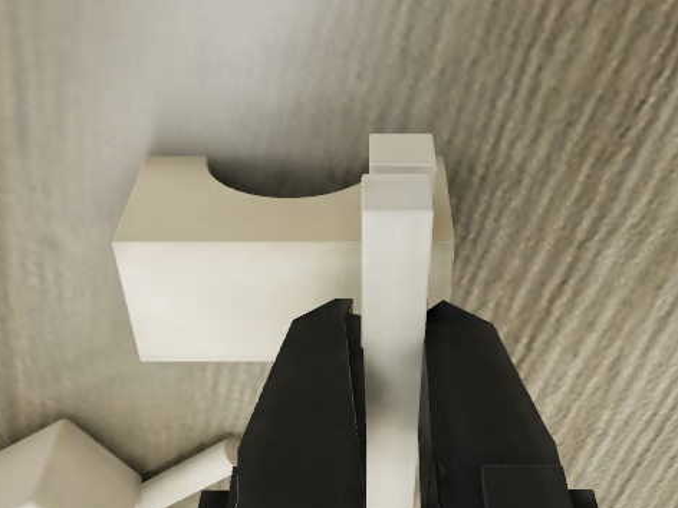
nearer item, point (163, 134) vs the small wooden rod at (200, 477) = point (163, 134)
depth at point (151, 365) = 0.211 m
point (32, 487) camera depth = 0.205 m
